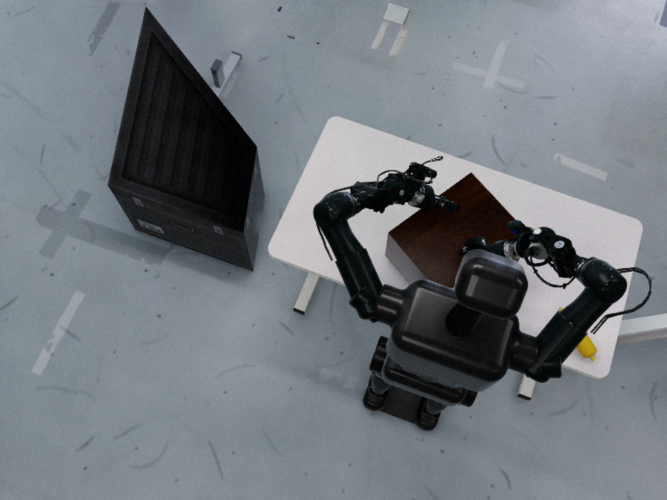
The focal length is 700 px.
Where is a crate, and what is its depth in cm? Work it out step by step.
Position in the image: (213, 181)
Edge pixels: (120, 122), (257, 151)
Size in pixels = sqrt((257 - 120)^2 + (151 - 122)^2) = 140 px
True size: about 58.1 cm
Distance = focal length * true size / size in pixels = 700 * 58.1 / 140 = 290.5 cm
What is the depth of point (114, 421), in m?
2.892
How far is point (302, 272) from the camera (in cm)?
314.6
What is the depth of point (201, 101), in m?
2.936
